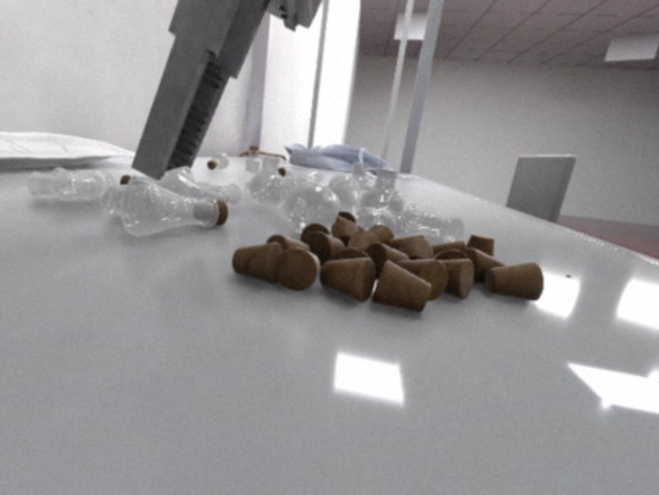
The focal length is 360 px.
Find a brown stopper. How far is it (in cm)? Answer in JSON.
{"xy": [454, 285], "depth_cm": 7.8}
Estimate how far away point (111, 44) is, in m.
0.414
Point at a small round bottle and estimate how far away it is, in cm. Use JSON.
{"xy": [262, 183], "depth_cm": 16.8}
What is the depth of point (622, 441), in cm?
4.1
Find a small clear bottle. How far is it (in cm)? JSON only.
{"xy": [315, 194], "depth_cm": 11.4}
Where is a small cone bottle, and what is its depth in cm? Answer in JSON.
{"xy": [147, 203], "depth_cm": 9.7}
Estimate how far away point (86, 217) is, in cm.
12.0
